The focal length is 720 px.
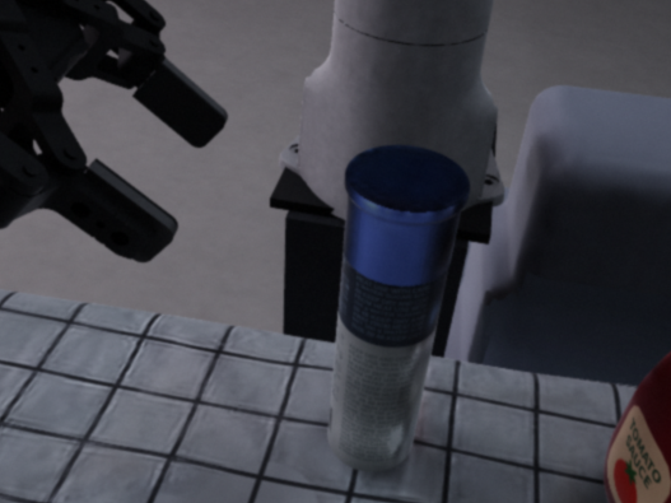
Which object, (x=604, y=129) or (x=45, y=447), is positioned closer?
(x=45, y=447)

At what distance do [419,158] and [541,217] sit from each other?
375 millimetres

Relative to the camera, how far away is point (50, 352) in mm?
425

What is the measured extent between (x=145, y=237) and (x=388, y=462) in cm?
18.9

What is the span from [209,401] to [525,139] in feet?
1.56

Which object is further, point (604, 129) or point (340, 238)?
point (604, 129)

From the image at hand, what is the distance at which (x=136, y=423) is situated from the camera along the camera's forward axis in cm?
38.9

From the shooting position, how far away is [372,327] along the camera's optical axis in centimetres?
31.0

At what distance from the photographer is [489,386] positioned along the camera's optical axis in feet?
1.38

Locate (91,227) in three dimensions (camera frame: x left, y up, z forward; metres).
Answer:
(0.084, 0.008, 0.249)

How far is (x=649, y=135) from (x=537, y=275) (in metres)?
0.16

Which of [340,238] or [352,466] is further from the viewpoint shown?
[340,238]

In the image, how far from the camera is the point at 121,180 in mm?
250

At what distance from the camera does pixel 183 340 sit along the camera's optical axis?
0.44 m

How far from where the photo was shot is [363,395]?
1.107 ft

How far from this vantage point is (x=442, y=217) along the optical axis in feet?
0.89

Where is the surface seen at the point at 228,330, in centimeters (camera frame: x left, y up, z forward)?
(6.6, -4.9, 44.8)
